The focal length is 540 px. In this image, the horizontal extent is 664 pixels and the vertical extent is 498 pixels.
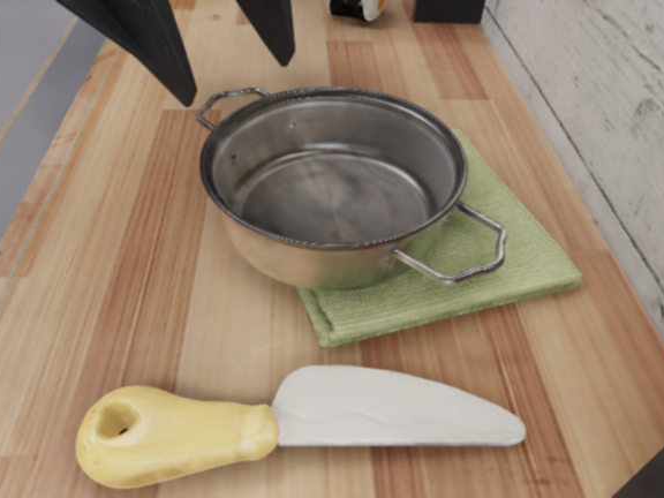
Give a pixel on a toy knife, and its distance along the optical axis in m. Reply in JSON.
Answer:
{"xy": [435, 417], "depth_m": 0.162}

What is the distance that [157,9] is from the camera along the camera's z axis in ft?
0.63

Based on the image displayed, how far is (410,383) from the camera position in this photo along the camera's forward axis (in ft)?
0.56

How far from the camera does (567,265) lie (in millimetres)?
207

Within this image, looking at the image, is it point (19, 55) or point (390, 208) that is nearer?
point (390, 208)

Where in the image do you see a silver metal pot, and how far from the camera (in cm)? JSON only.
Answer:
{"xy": [338, 172], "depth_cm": 24.2}

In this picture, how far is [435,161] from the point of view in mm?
222

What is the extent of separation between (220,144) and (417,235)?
0.09 metres

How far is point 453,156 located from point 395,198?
34 millimetres

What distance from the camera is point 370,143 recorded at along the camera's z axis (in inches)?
9.71

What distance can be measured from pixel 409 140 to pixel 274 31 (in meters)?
0.08

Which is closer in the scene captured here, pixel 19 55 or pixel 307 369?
pixel 307 369

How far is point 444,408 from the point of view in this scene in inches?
6.46

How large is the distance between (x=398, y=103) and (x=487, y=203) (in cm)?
5.7

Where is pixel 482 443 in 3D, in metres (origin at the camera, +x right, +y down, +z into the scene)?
(0.044, 0.057, 0.158)

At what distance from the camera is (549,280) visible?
0.659 feet

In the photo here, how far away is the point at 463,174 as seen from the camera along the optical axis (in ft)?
0.64

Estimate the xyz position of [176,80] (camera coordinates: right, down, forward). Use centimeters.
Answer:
(-6.0, -6.5, 21.0)

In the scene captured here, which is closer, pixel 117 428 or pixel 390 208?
pixel 117 428
